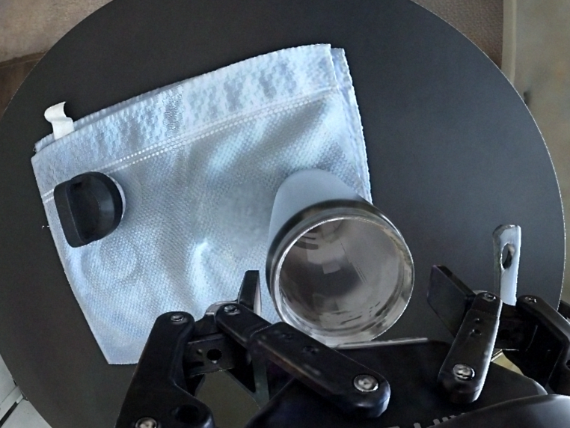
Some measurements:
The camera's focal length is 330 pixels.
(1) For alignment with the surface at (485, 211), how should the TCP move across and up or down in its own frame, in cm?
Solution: Right: 23.1 centimetres; down: 1.4 centimetres
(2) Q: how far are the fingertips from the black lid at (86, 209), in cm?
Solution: About 28.8 centimetres
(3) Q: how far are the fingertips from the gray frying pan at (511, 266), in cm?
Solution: About 24.5 centimetres
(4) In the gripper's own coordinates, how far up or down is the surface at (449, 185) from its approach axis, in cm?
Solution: Up: 1.9 centimetres
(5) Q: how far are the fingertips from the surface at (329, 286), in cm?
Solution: About 8.1 centimetres
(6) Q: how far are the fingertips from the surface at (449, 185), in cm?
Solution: About 26.8 centimetres
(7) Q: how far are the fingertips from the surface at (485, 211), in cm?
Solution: About 31.0 centimetres
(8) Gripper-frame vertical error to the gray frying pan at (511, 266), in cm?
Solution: Down: 5.3 centimetres
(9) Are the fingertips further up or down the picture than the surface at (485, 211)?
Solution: Down
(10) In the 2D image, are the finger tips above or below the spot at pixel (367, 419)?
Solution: Above
